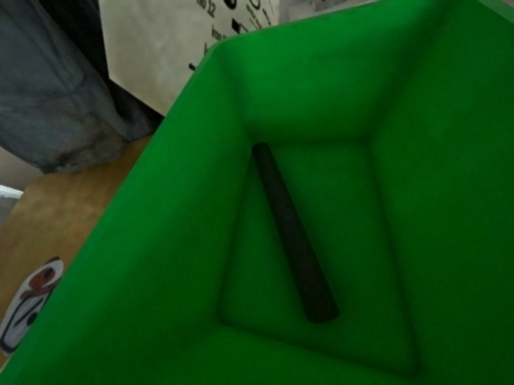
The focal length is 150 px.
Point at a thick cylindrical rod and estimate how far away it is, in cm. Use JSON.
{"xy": [275, 186], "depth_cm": 9.5}
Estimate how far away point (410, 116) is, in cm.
7.4
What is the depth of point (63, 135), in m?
0.163
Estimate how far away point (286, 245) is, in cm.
8.0
